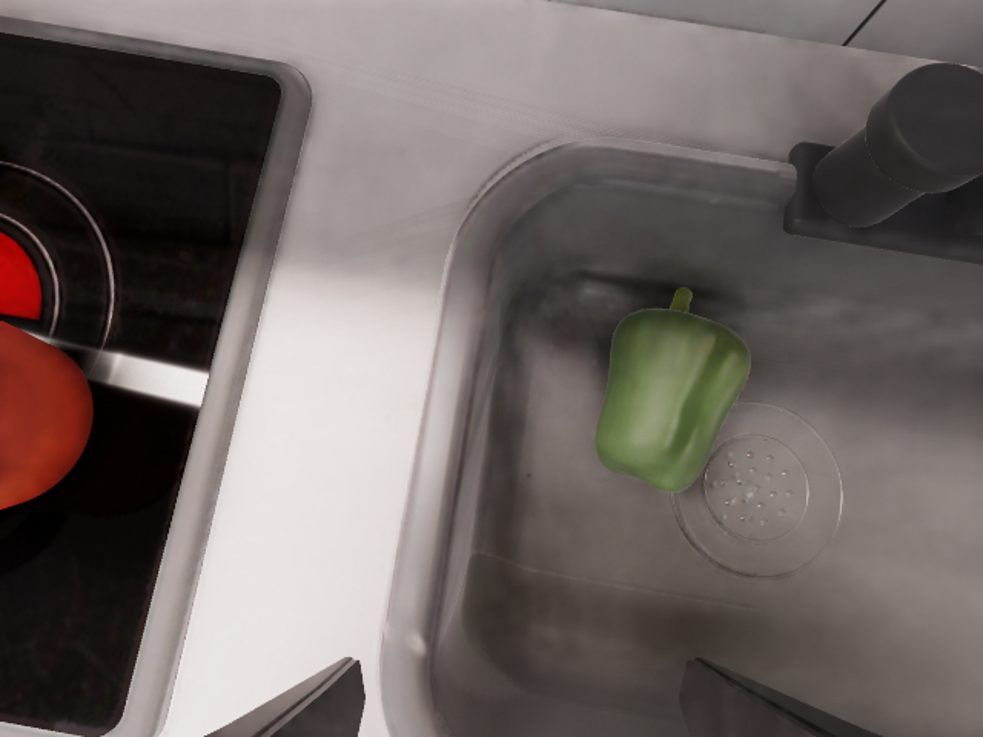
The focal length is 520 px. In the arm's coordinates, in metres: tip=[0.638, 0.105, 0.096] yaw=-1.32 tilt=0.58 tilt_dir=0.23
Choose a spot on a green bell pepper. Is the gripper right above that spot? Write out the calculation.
Green bell pepper: pixel (696, 361)
Where the gripper would land: (503, 560)
Gap right in the image ~ 0.057 m
Gap up in the image ~ 0.067 m
Image right, in the arm's axes = (cos(yaw), sin(yaw)) = (cos(-1.32), sin(-1.32)) = (0.248, -0.969)
Image up, in the arm's axes = (-sin(yaw), cos(yaw)) = (0.969, 0.248)
Move = gap right * image right + gap up * image up = 0.057 * (0.248, -0.969) + 0.067 * (0.969, 0.248) = (0.079, -0.039) m
Goal = tip + move = (0.638, 0.105) + (0.079, -0.039) = (0.717, 0.066) m
Length of the move = sqrt(0.079**2 + (-0.039)**2) = 0.088 m
Lined up (within 0.02 m)? 0.088 >= 0.02, so no
